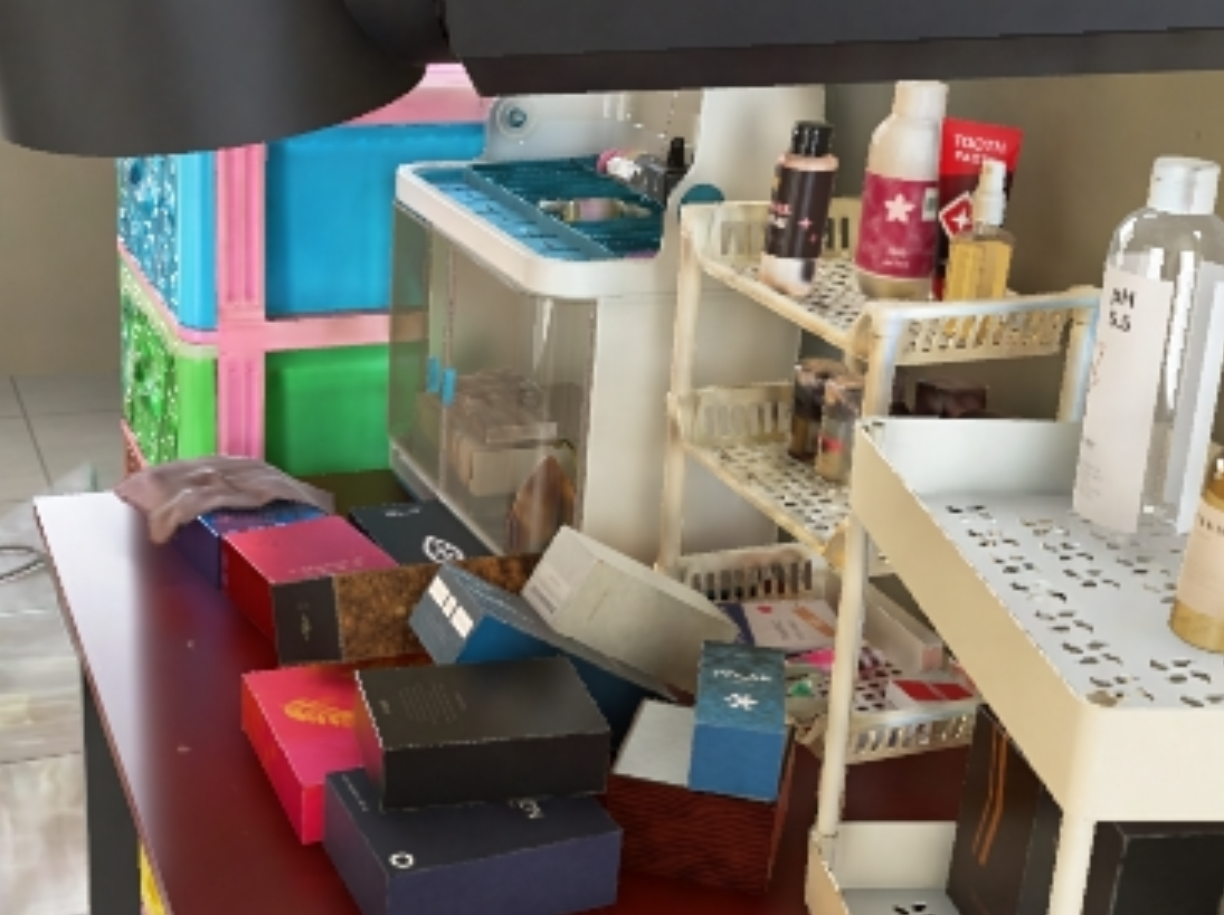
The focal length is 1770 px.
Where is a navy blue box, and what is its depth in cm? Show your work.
Location: (437, 866)
Opposite edges: (329, 854), (616, 886)
Apparent span = √((616 − 329)² + (886 − 854)²) = 289 px
Actual span ≈ 17.9 cm
Distance = focal length × actual span ÷ apparent span = 1770 × 17.9 ÷ 289 = 109.6 cm
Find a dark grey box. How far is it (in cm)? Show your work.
Location: (397, 728)
Opposite edges: (356, 742), (606, 724)
Apparent span = √((606 − 356)² + (742 − 724)²) = 251 px
Actual span ≈ 16.0 cm
Distance = focal length × actual span ÷ apparent span = 1770 × 16.0 ÷ 251 = 112.8 cm
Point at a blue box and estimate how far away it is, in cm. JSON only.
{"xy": [736, 765], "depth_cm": 107.8}
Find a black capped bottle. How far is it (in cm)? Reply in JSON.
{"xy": [786, 269], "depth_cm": 120.1}
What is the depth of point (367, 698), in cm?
110.7
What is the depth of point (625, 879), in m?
1.110
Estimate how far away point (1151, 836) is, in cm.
88.1
